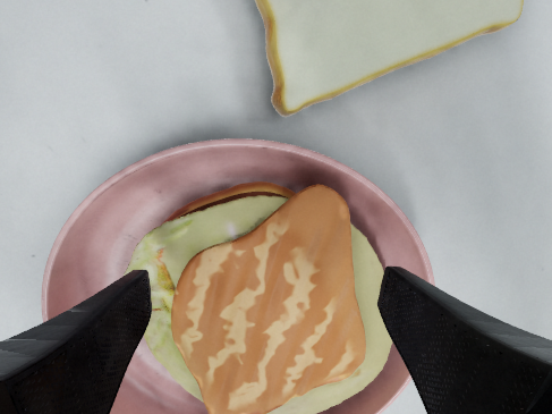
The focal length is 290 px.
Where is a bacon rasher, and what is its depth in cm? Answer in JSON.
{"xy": [263, 294], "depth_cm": 15.5}
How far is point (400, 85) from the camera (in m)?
0.150
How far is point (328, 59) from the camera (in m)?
0.126
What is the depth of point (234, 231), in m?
0.147
